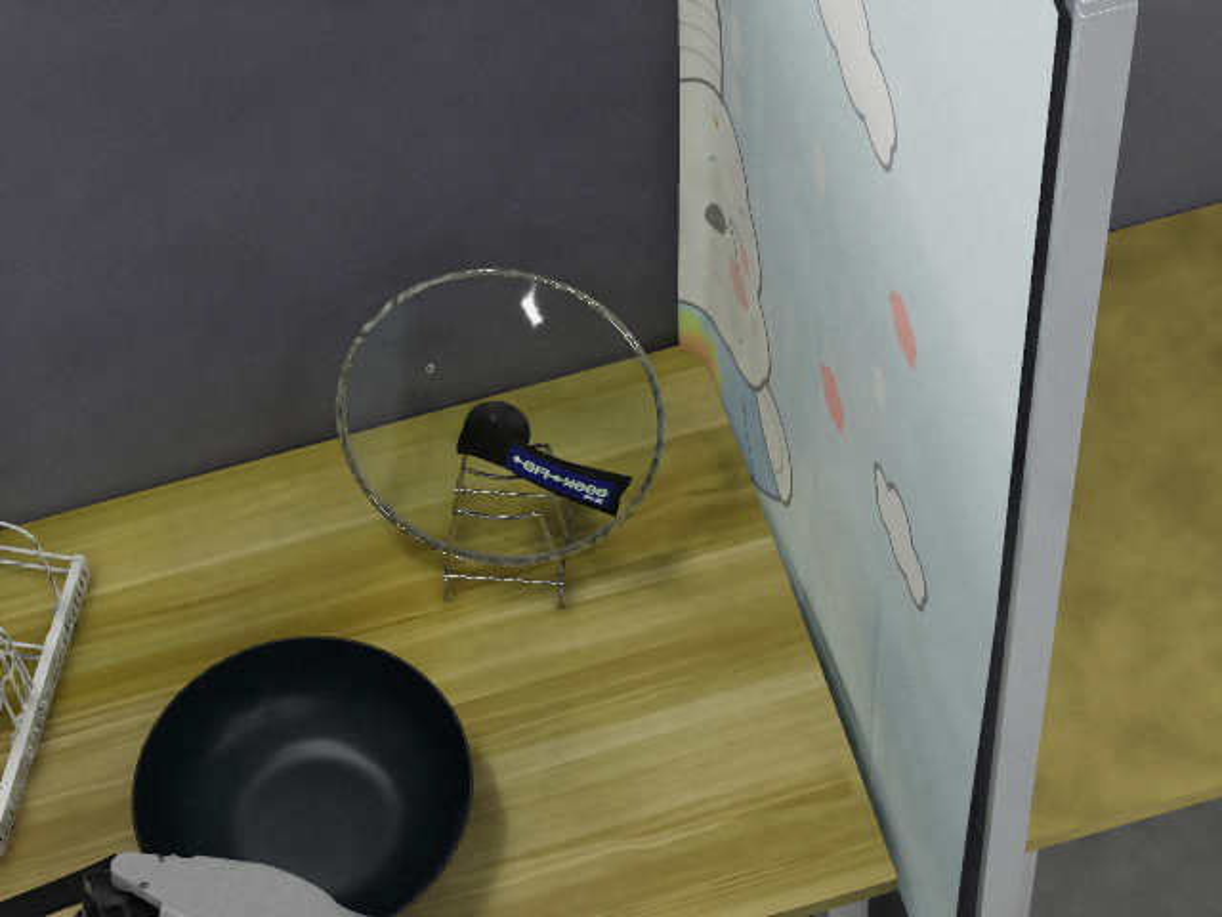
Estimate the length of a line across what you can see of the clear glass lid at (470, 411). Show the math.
Physical size ~ 30.3 cm
Edges: (336, 407), (664, 417)
Apparent size = sqrt((664 - 336)**2 + (417 - 407)**2) = 328 px
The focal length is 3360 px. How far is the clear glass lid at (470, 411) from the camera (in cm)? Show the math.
Depth = focal length * physical size / apparent size = 3360 * 30.3 / 328 = 310.4 cm
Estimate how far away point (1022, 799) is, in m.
2.673
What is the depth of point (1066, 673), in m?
3.116
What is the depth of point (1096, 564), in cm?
317.6
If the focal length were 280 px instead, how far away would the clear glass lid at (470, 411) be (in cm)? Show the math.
Depth = focal length * physical size / apparent size = 280 * 30.3 / 328 = 25.9 cm
